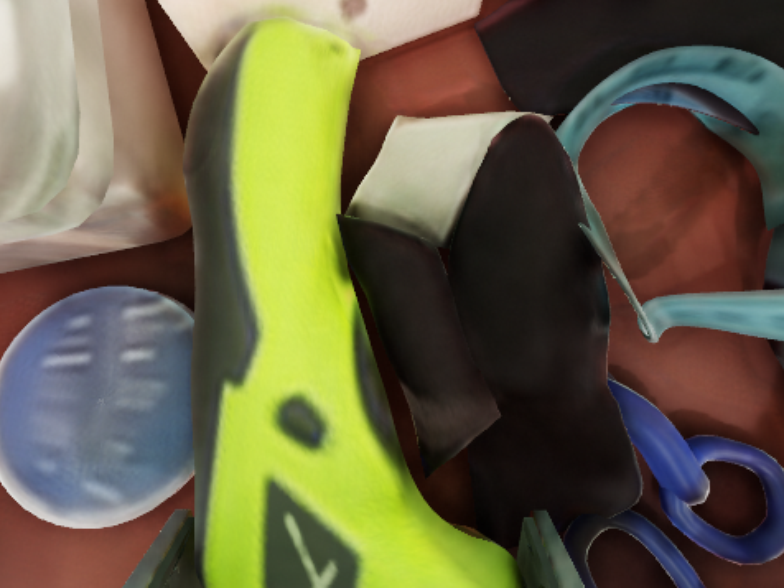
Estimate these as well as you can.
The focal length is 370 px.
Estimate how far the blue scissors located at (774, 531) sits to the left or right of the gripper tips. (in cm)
right by 11.9 centimeters
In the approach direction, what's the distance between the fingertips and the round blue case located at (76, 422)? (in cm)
about 2.3 centimeters
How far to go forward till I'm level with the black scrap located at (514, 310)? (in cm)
about 1.9 centimeters
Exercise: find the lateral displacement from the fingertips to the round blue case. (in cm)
left by 8.8 centimeters
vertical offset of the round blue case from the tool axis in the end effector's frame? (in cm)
up by 2.1 centimeters
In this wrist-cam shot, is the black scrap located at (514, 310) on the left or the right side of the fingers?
right
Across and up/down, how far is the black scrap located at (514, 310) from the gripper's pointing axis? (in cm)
right by 4.0 centimeters and up by 6.0 centimeters
